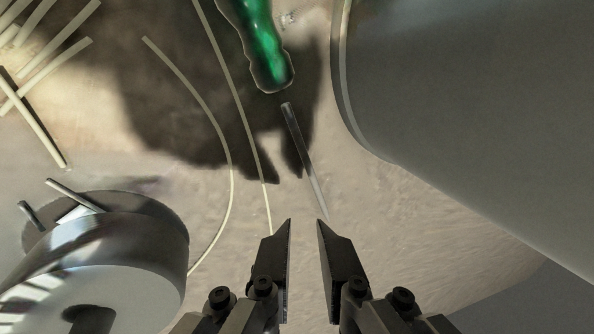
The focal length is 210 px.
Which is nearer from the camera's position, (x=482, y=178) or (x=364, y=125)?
(x=482, y=178)

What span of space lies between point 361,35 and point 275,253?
11.2 centimetres

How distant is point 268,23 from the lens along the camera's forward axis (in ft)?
0.311

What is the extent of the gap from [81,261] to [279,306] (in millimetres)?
92

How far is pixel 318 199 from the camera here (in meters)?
0.172

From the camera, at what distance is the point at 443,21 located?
0.066 meters

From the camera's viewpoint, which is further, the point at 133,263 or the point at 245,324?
the point at 133,263

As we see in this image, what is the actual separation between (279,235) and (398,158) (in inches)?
3.32

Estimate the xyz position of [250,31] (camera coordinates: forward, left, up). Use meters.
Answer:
(0.094, 0.021, 0.062)

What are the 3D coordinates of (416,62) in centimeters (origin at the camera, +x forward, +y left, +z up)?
(7.8, -4.5, 3.9)

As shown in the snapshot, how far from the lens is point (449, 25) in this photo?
65 millimetres

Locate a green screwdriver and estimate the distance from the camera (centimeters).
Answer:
[257, 24], 9.2 centimeters

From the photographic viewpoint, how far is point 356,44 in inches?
4.25

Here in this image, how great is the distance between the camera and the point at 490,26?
5.5cm

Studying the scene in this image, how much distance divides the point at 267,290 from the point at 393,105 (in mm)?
93

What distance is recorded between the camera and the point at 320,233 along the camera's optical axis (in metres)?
0.110

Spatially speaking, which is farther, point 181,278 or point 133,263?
point 181,278

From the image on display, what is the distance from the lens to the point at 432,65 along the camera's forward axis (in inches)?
2.86
